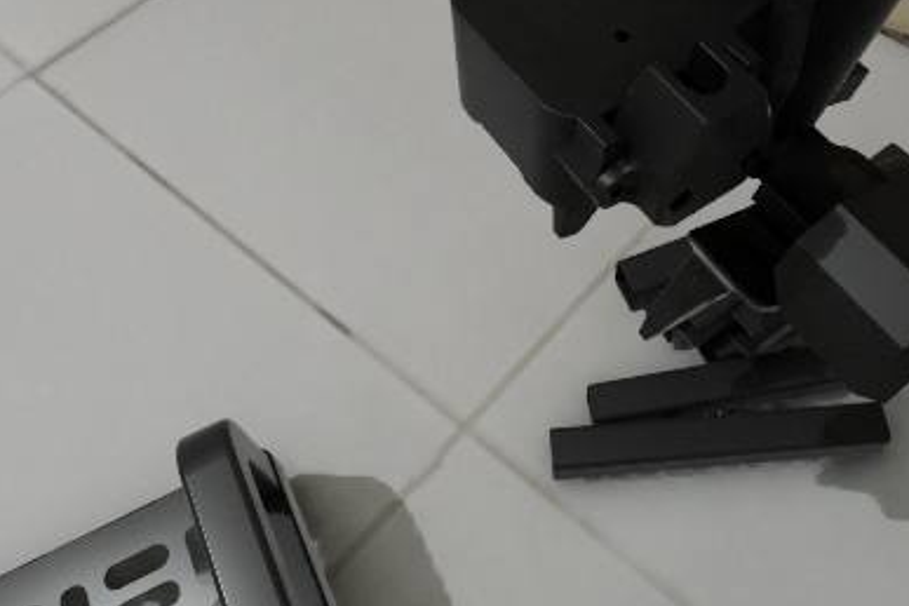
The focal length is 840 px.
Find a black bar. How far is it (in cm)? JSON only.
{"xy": [741, 447], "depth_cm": 41.9}
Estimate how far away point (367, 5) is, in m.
0.603
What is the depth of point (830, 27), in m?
0.189
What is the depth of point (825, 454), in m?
0.432
